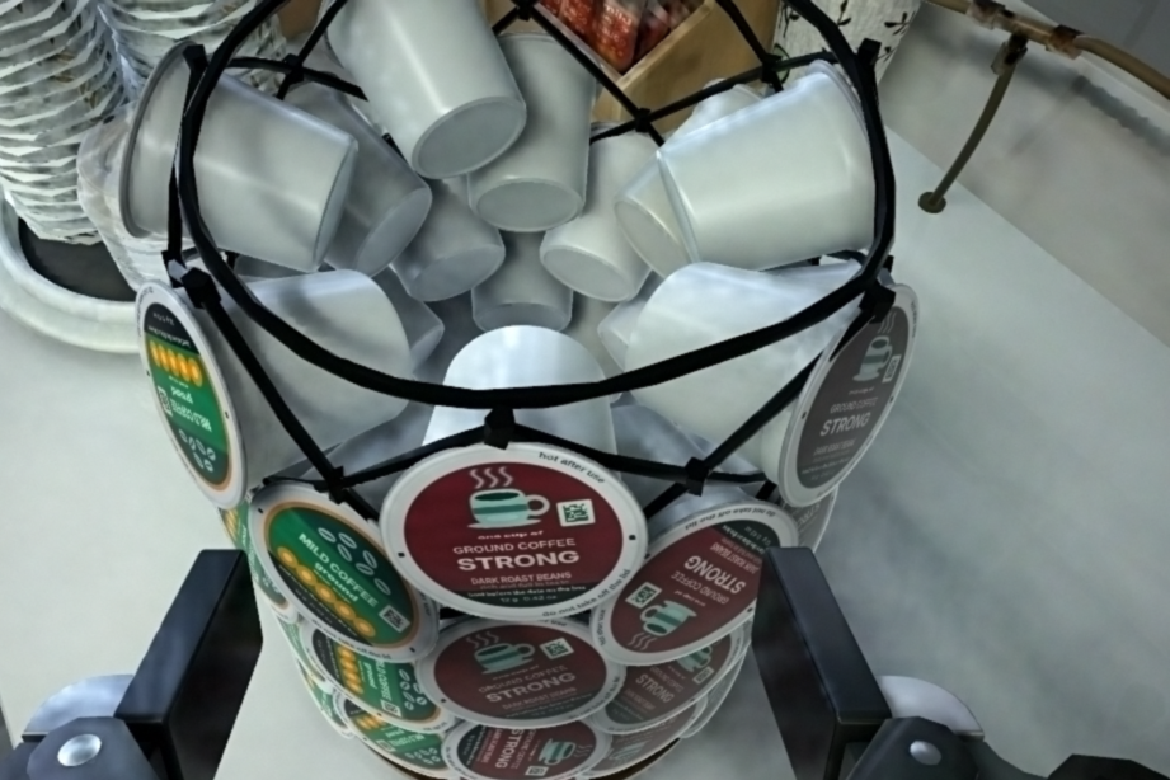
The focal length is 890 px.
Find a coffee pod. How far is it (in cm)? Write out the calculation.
Pixel: (475, 539)
Endpoints: (379, 531), (647, 531)
Size in the image = 647 - 379 = 268 px
Physical size ≈ 5.0 cm
Depth = focal length * physical size / size in the image = 890 * 5.0 / 268 = 16.6 cm
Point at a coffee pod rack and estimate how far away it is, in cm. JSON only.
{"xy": [179, 192], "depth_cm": 17.3}
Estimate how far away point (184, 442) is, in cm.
19.2
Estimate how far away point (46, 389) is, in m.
0.47
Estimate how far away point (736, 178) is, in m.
0.21
